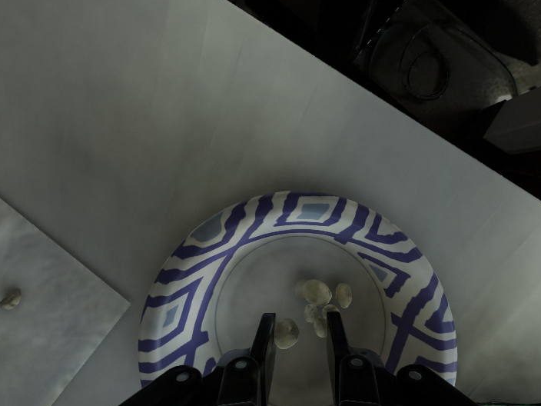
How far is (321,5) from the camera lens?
0.507 metres

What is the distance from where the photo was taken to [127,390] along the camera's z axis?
184 mm

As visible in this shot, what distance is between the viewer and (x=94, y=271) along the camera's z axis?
181mm

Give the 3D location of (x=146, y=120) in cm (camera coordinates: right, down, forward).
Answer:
(-7.2, -5.1, 17.1)

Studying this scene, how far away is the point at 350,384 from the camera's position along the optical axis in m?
0.088

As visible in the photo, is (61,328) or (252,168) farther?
(61,328)

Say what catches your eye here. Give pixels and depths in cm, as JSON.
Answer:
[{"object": "popcorn", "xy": [283, 332], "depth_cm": 13.6}]

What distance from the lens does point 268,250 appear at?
16.4cm

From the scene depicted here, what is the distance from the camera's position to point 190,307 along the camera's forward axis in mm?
153

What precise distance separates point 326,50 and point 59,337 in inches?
27.94

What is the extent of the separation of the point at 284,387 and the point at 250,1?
2.955ft

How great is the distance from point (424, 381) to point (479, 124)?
0.957 meters

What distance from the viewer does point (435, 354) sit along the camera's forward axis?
124 millimetres

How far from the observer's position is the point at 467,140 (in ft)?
2.553

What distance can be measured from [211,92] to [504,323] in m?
0.221

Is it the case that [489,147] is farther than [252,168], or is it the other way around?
[489,147]

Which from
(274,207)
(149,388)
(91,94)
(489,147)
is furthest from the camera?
(489,147)

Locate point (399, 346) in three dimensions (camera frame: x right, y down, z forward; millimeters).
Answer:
(71, 76, 145)
